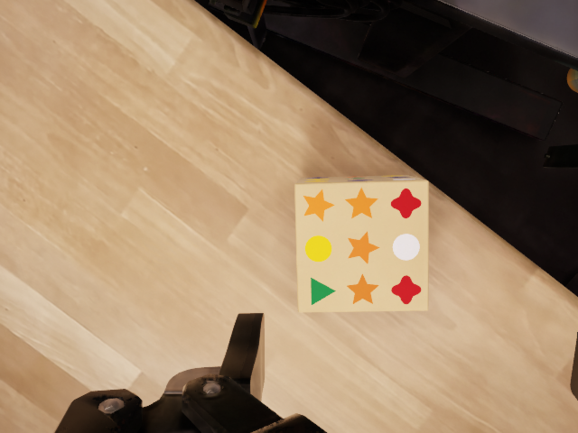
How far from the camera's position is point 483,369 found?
300 mm

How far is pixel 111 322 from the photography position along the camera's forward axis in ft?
1.002

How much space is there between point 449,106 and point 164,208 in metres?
0.804

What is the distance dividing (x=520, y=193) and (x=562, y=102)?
0.170 m

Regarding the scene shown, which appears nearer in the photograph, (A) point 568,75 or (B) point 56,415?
(B) point 56,415

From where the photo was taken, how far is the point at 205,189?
0.295 metres

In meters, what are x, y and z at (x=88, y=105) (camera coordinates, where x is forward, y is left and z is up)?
(0.292, 0.105, 0.058)

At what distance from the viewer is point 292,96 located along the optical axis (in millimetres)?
287

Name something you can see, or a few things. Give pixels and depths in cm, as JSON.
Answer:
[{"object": "patterned cube", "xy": [386, 230], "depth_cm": 23.6}]

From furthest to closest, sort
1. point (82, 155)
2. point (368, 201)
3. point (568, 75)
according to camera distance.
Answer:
1. point (568, 75)
2. point (82, 155)
3. point (368, 201)

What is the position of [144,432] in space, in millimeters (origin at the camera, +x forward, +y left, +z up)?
(107, 28, -41)

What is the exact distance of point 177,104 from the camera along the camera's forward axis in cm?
29.0

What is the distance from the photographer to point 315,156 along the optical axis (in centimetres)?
29.0

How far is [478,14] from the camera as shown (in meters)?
0.273

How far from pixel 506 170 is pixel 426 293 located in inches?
33.11

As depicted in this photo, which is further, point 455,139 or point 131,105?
point 455,139

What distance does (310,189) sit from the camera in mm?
236

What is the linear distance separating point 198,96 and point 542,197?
34.50 inches
